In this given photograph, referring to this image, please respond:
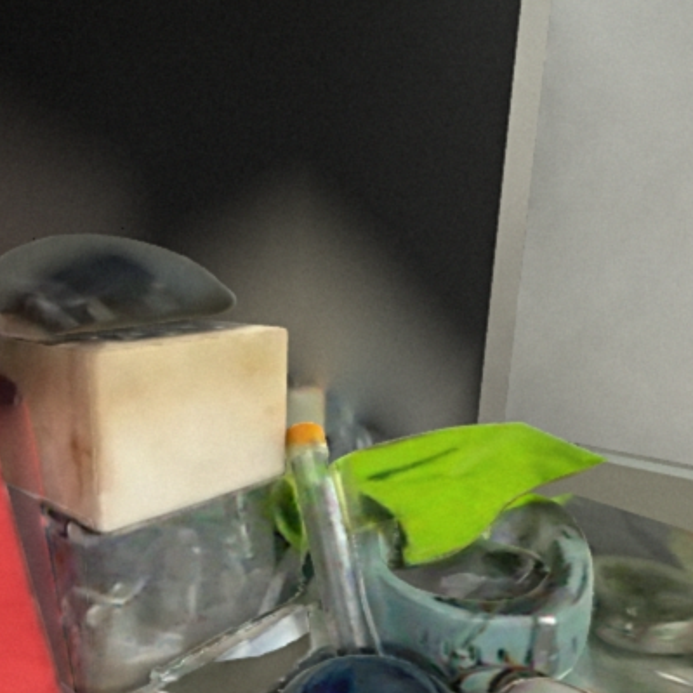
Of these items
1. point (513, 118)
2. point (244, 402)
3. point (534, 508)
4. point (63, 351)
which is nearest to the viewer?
point (63, 351)

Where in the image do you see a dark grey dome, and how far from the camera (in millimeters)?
(18, 294), 186 millimeters

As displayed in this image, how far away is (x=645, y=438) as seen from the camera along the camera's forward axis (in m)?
0.52

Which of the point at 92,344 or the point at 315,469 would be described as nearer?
the point at 92,344

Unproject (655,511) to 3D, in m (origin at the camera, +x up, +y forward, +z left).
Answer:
(-0.080, 0.346, -0.142)

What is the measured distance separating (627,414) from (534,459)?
0.895 feet

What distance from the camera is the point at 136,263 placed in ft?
0.66

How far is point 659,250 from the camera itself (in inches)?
20.01

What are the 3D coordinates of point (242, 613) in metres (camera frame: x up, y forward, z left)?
(-0.096, 0.238, 0.038)

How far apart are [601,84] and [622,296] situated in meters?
0.14

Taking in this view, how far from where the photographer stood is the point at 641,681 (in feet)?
0.62

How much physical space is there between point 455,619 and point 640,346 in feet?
1.22

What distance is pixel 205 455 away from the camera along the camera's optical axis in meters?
0.21

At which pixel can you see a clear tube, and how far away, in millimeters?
[325, 546], 220 millimeters

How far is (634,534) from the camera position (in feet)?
1.01

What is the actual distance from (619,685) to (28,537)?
18.1cm

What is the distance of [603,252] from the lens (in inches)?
20.80

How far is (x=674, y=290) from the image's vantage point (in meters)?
0.50
